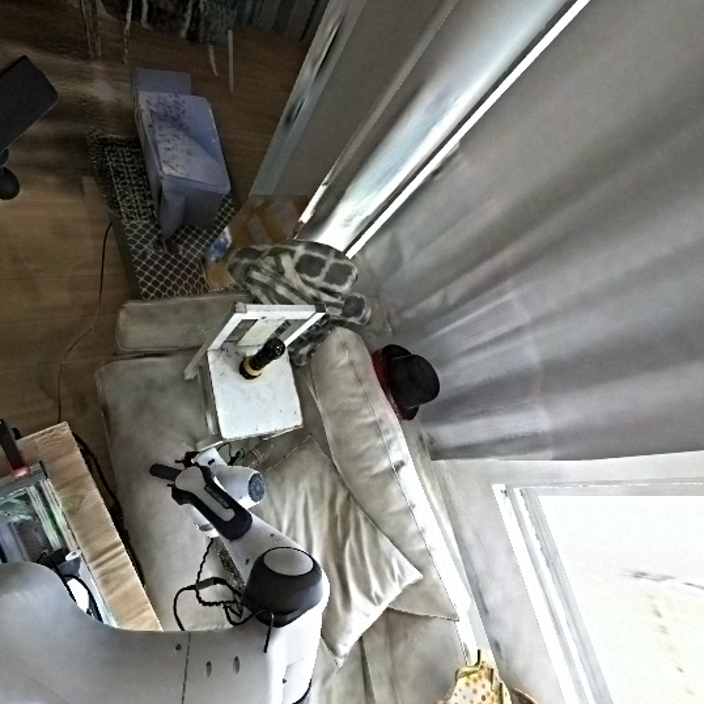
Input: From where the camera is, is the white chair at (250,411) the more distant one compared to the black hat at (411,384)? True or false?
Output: False
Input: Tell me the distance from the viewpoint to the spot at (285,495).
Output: 1.080 meters
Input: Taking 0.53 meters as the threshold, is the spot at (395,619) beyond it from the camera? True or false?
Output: True
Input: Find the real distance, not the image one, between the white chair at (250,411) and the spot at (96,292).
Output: 1.069 meters
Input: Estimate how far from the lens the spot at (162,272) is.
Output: 1.687 meters
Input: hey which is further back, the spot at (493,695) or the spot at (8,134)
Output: The spot at (493,695)
